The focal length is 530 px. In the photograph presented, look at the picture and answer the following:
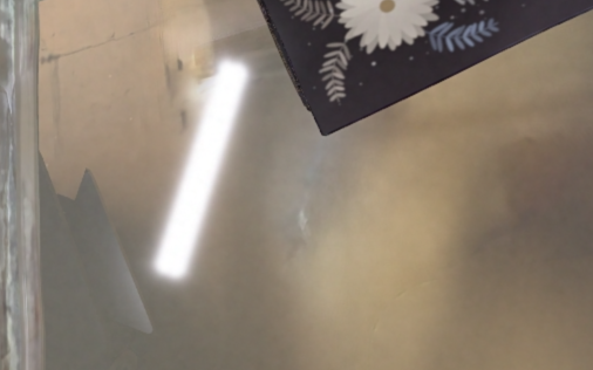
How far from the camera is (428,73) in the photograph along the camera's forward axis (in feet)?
1.079

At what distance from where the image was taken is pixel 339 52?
0.343 metres

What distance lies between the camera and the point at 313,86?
34.1 cm

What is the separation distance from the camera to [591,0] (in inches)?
12.63

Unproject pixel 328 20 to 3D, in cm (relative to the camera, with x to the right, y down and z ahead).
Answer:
(1.9, -10.5, 34.9)

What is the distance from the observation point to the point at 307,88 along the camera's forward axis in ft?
1.120

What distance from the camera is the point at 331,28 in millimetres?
348

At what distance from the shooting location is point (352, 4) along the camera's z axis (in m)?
0.349

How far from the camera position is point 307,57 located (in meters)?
0.346

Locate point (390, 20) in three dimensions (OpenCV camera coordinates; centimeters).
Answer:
(5.7, -10.1, 34.1)

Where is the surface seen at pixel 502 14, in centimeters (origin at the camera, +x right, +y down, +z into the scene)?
(11.8, -9.8, 32.9)

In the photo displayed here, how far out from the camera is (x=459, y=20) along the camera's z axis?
0.333 metres
